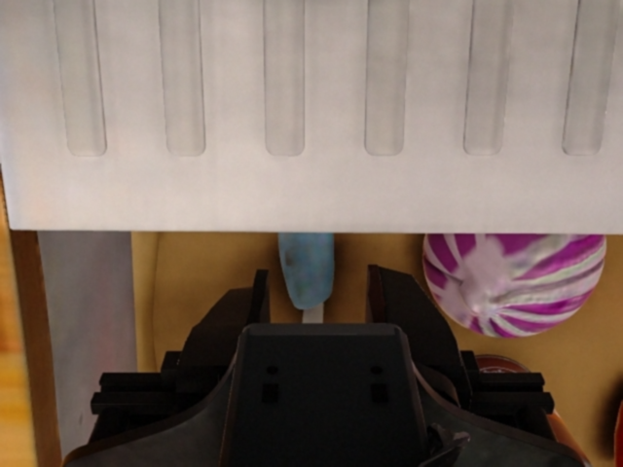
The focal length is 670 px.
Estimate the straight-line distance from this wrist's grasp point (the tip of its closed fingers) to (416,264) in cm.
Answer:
5.8

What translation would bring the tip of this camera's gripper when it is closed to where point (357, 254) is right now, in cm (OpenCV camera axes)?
(1.4, -1.3, 4.6)

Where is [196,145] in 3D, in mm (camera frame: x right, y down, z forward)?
(-21, -16, 121)

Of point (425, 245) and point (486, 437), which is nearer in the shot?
point (486, 437)

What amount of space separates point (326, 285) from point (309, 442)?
0.13 m

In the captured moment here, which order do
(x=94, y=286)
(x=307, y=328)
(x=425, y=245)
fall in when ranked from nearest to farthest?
(x=307, y=328), (x=94, y=286), (x=425, y=245)

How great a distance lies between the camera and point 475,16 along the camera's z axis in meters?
0.12

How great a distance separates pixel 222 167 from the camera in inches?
4.84

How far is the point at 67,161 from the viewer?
4.82 inches

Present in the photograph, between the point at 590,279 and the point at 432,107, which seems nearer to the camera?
the point at 432,107

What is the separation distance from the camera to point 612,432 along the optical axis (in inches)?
9.39

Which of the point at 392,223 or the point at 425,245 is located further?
the point at 425,245

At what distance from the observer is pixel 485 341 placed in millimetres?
234

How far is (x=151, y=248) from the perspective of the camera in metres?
0.22

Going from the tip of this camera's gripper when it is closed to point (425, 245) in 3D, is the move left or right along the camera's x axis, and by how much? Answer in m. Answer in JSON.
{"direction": "right", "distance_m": 0.033}

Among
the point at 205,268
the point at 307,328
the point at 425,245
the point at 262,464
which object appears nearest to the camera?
the point at 262,464

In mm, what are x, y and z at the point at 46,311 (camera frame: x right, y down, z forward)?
(-57, 17, 143)

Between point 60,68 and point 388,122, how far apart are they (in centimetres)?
5.8

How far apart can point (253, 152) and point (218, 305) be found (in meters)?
0.06

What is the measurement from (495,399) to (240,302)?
0.215 feet

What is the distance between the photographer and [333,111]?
120mm

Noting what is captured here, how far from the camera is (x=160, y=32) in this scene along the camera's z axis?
4.54 inches

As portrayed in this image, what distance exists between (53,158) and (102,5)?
0.095 ft

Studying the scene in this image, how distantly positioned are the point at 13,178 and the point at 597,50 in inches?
4.23

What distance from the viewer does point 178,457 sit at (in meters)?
0.13

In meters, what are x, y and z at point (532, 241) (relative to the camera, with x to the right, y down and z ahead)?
(0.059, 0.002, 0.178)

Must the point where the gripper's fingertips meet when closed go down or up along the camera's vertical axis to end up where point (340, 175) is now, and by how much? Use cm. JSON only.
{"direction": "up", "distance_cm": 3.1}
